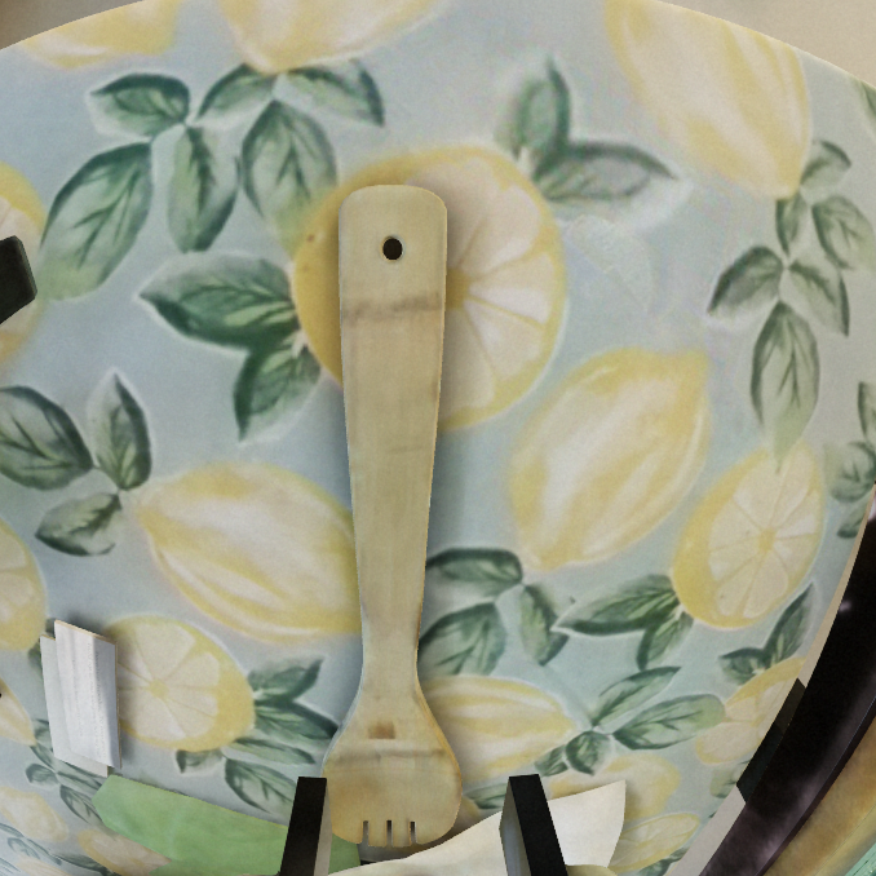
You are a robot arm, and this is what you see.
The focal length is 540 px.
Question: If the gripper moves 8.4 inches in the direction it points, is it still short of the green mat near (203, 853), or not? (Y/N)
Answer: N.

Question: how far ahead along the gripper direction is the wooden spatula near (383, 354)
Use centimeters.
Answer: Approx. 5.2 centimeters.

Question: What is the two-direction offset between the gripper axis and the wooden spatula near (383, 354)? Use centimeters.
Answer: You'd move 0.8 centimeters to the left and 10.0 centimeters up.

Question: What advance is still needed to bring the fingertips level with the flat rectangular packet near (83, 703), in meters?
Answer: Looks like 0.074 meters.

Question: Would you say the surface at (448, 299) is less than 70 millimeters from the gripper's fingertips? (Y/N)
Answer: N.

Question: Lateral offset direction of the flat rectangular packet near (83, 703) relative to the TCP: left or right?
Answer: Left.

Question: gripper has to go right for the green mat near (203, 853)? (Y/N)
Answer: N.

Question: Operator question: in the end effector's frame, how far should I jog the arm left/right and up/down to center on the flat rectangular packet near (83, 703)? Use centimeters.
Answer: In the tool frame, pointing the fingers straight at the flat rectangular packet near (83, 703) calls for a shift of 14.2 centimeters to the left and 3.9 centimeters down.

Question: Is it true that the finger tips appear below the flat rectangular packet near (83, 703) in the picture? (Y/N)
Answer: Y.

